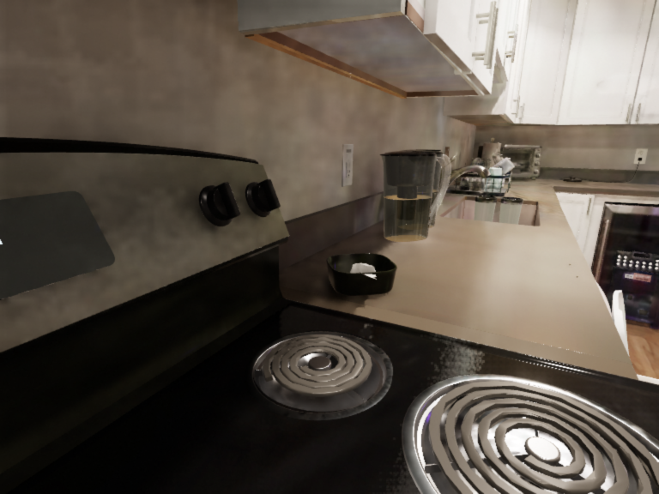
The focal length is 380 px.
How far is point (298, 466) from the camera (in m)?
0.340
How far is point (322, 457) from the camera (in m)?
0.350
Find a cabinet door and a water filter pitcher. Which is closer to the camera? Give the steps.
Cabinet door: pixel (456, 45), depth: about 71.4 cm
Water filter pitcher: pixel (399, 222), depth: about 111.0 cm
Compare the depths: 71.4 < 111.0
Answer: cabinet door
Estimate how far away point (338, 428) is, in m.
0.386
